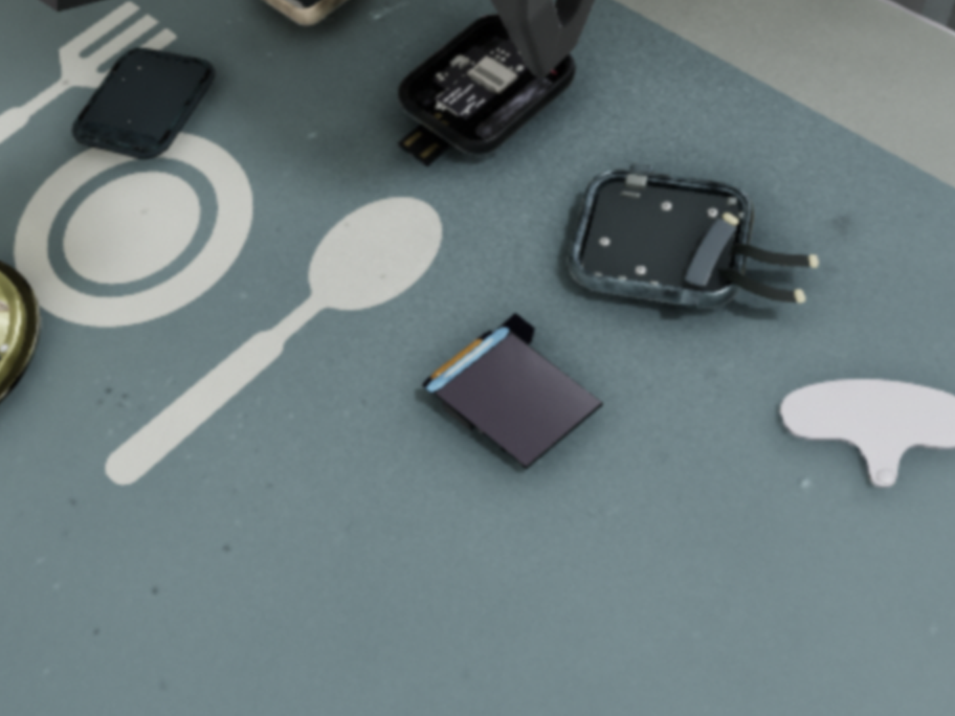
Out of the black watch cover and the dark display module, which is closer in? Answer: the dark display module
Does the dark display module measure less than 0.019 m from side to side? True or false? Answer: false
